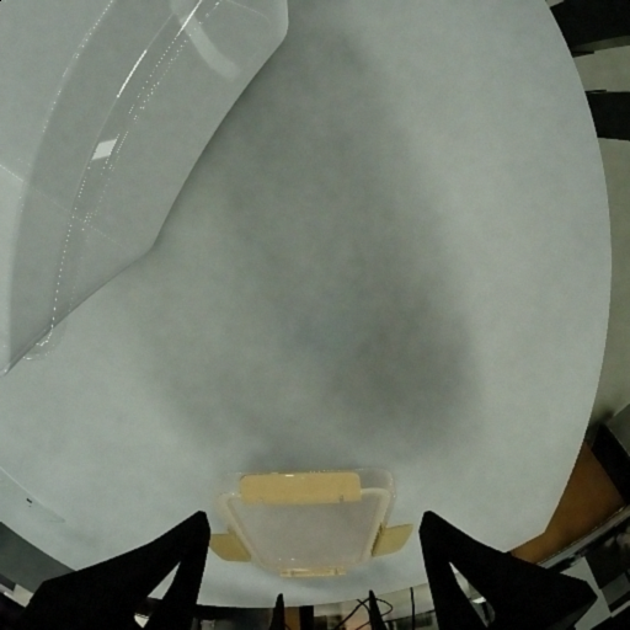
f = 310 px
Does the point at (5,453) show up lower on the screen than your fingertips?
No.

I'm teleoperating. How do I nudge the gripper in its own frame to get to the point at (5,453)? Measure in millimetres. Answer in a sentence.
In the tool frame, the offset from the fingertips to the point at (5,453) is 311 mm left, 64 mm down and 59 mm forward.

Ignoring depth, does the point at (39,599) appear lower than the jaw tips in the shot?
Yes.

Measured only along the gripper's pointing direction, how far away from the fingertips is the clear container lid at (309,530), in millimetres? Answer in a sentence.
The approach-axis offset between the TCP and the clear container lid at (309,530) is 56 mm.

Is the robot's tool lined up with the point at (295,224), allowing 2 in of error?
No

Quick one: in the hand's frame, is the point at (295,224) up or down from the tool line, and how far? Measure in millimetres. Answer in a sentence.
The gripper's vertical error to the point at (295,224), expressed in its own frame, is 115 mm up.

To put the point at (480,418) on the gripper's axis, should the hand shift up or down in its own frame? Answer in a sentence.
To aim directly at the point at (480,418), the end effector must shift, in its own frame, up.

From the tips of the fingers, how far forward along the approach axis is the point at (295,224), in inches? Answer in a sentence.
The forward offset of the point at (295,224) from the gripper's fingertips along the approach axis is 0.5 in.

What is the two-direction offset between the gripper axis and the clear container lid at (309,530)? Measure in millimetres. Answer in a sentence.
The sideways and vertical offset from the gripper's axis to the clear container lid at (309,530) is 4 mm left and 68 mm down.

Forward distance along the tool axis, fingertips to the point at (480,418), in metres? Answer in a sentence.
The approach depth from the fingertips to the point at (480,418) is about 0.048 m.

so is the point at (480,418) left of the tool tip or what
No

